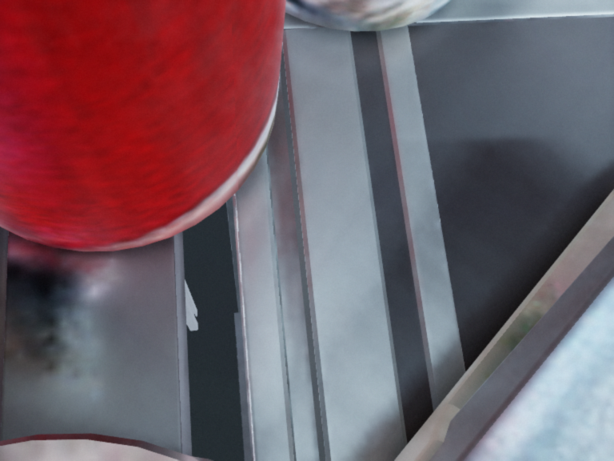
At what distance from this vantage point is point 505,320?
0.192 m

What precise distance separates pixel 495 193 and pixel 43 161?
0.427 feet

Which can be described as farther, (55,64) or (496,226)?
(496,226)

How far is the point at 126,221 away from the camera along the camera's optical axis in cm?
16.6

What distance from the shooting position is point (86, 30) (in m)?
0.094

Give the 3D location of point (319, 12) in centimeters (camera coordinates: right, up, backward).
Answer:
(0.4, 6.7, -20.9)

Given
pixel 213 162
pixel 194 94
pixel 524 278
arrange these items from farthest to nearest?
pixel 524 278 > pixel 213 162 > pixel 194 94

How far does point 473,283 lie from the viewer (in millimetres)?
195

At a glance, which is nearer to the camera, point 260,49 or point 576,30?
point 260,49

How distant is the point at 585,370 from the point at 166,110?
0.305 ft

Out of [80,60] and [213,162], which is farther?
[213,162]

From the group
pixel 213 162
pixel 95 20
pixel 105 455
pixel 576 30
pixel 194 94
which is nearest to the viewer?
pixel 105 455

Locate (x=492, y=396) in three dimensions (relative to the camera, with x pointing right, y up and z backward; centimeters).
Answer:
(3.9, -3.5, -14.6)

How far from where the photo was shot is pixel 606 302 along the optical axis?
5.31 inches

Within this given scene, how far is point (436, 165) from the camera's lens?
206 mm

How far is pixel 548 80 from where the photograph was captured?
217 mm

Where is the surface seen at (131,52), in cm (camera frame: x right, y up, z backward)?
(-2.7, 2.7, -10.4)

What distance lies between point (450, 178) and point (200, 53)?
0.354 feet

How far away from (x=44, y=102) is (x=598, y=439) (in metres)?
0.115

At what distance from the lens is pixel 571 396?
0.427ft

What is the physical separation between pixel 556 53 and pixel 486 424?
0.137 meters

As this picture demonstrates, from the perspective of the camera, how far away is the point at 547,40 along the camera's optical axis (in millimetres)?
222
